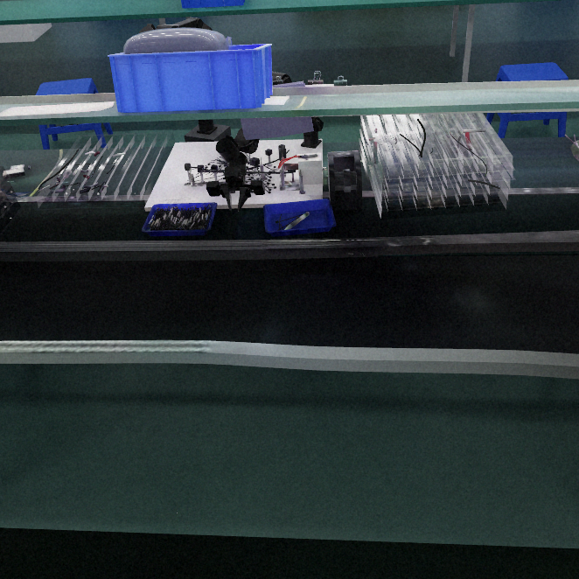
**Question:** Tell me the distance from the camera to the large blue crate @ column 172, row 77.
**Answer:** Close to 181cm.

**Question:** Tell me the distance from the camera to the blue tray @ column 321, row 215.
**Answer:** Close to 221cm.

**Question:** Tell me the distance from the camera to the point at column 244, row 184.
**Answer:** Close to 218cm.

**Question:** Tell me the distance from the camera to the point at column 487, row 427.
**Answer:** Close to 241cm.

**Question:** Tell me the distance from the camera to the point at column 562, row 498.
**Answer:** Close to 215cm.

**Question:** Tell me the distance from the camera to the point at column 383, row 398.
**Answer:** Close to 255cm.

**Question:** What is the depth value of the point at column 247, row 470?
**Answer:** Roughly 232cm.

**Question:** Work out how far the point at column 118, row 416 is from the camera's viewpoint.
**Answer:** The camera is 257cm from the point at column 118, row 416.

